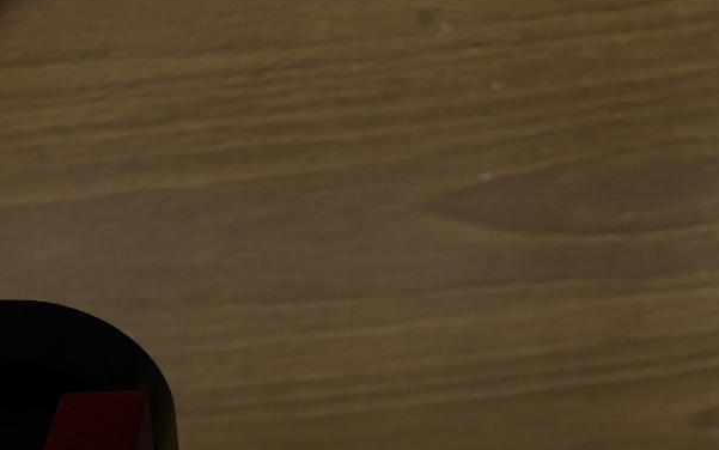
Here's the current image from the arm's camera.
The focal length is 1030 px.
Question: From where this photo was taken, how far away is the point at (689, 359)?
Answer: Approx. 11.6 inches

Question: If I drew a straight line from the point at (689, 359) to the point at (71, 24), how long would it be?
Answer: Approx. 8.2 inches

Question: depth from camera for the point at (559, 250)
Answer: Approx. 11.8 inches

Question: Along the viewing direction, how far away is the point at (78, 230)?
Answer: Approx. 11.8 inches

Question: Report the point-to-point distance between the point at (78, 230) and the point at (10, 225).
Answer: Approx. 0.8 inches

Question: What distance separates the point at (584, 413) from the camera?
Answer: Approx. 11.5 inches

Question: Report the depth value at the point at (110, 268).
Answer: Approx. 11.8 inches

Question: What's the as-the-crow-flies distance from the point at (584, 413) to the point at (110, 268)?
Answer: Approx. 5.6 inches

